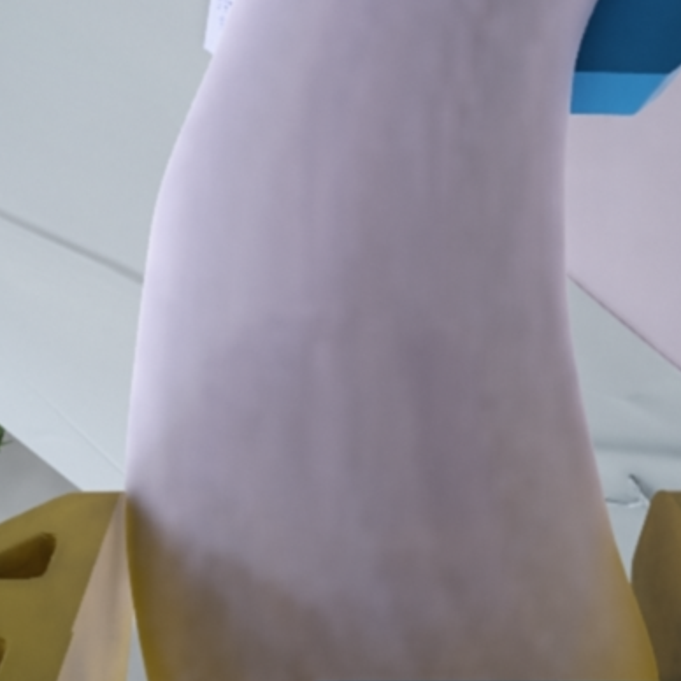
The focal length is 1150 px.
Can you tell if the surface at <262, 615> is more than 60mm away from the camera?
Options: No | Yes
Yes
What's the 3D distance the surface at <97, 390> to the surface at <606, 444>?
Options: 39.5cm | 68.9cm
68.9cm
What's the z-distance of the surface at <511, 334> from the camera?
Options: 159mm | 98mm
98mm
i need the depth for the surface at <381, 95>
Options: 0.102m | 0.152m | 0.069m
0.102m
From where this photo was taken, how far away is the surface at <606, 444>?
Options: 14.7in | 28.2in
28.2in
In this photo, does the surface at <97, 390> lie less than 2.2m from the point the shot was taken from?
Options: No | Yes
Yes
